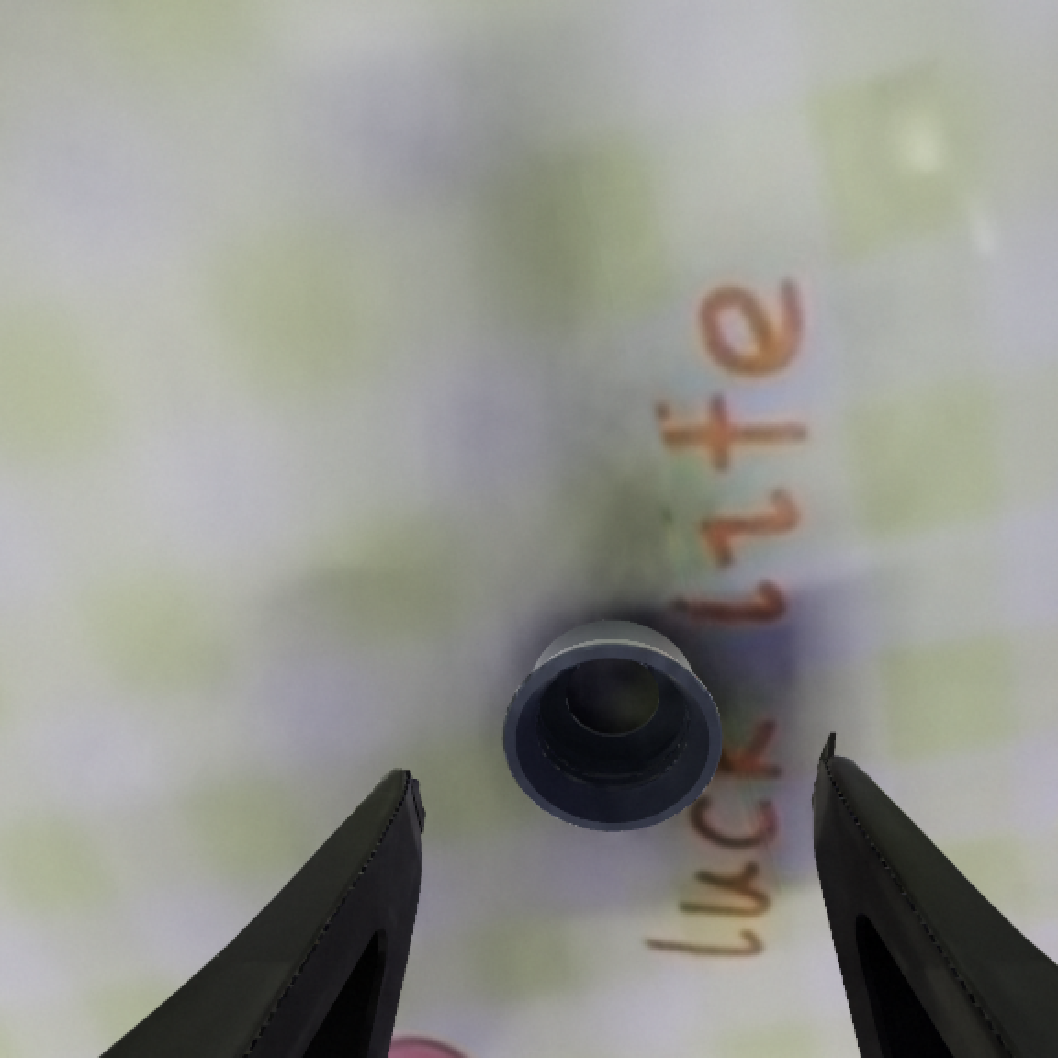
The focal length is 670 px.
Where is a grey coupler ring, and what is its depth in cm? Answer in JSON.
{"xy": [686, 731], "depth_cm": 11.7}
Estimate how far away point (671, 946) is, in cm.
14.5
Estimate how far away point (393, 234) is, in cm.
10.1
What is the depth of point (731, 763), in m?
0.130
